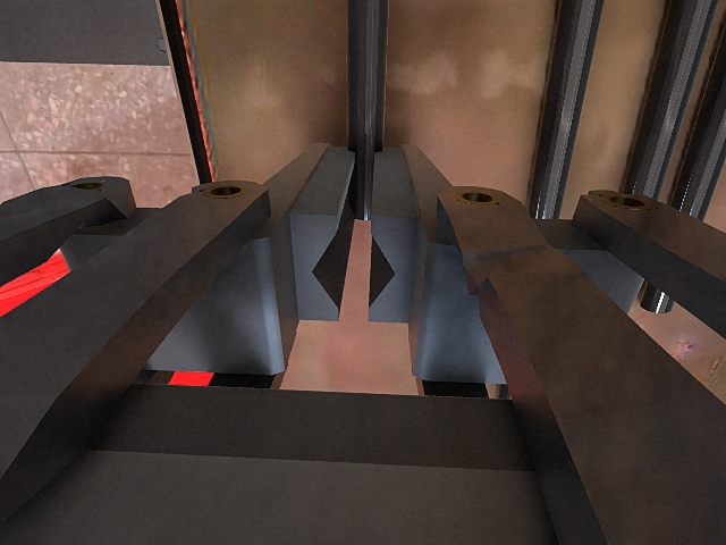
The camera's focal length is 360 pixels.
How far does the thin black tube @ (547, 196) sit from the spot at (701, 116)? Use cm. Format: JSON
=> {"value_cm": 4.7}
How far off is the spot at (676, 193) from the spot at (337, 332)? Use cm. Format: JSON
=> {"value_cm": 13.1}
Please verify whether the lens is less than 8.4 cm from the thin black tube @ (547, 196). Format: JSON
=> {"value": false}
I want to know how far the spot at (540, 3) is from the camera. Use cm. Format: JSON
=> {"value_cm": 9.9}
